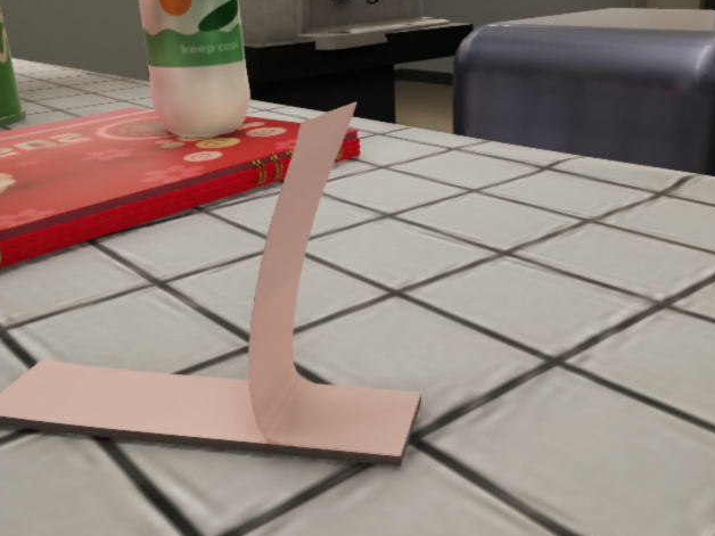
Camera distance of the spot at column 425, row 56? Approximately 61.0 centimeters
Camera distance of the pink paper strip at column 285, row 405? Approximately 13.2 centimeters
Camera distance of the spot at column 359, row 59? Approximately 57.1 centimeters
